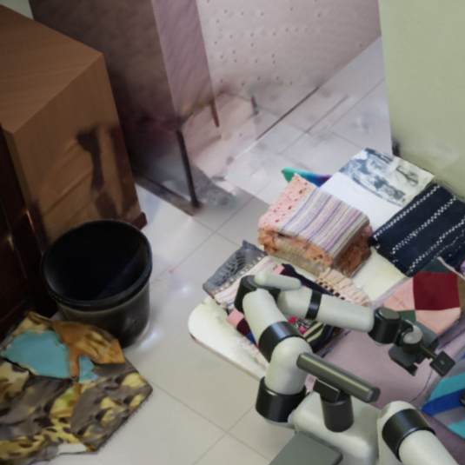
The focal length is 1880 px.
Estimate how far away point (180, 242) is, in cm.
570.2
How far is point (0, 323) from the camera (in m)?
5.362
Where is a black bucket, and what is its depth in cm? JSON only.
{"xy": [116, 297], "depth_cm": 520.2}
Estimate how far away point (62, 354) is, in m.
5.266
